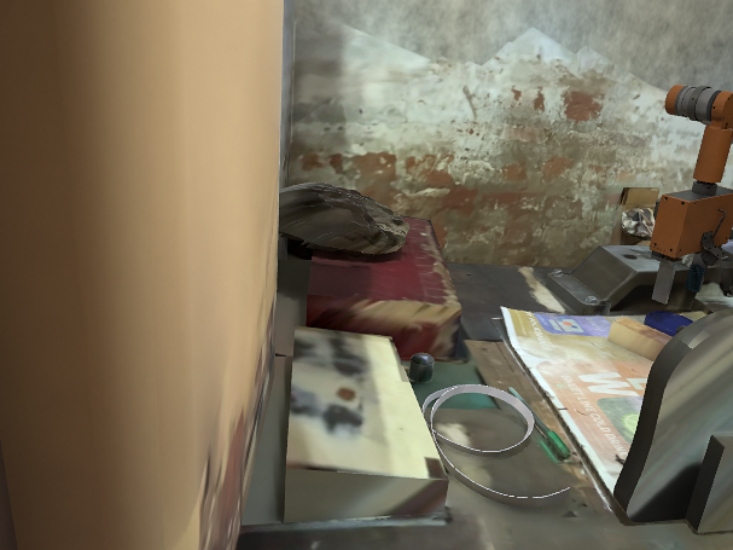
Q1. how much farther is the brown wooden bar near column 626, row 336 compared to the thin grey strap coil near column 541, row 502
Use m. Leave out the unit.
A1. 0.343

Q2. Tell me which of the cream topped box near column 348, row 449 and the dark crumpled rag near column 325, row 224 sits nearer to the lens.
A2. cream topped box

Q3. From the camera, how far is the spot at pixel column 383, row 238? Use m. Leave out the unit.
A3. 0.991

